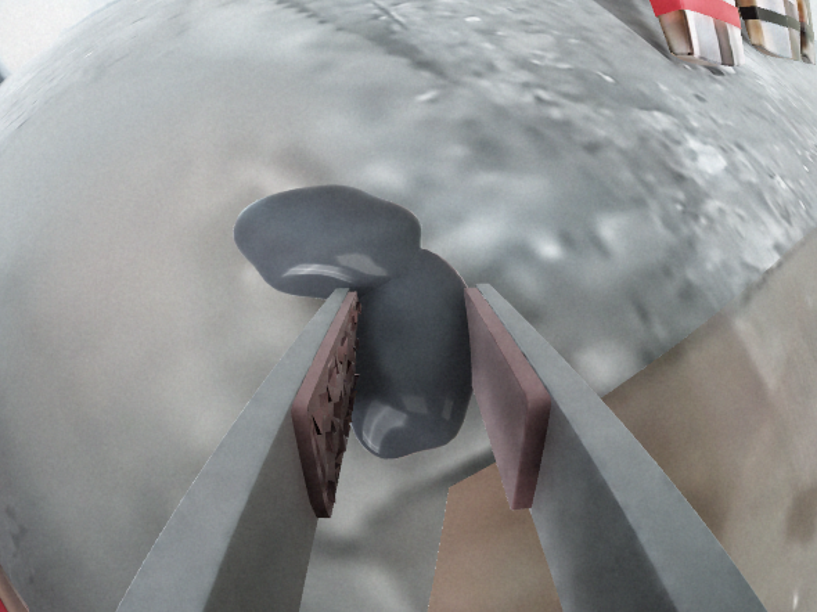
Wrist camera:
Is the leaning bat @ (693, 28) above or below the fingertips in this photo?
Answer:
In the photo, the leaning bat @ (693, 28) is above the fingertips.
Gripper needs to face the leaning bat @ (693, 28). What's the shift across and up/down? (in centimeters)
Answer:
Go 20.6 centimetres to the right and 18.3 centimetres up.
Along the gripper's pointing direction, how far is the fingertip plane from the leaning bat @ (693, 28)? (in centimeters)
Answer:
Estimated 14.2 centimetres.
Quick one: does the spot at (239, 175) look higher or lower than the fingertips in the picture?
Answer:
In the picture, the spot at (239, 175) appears higher than the fingertips.
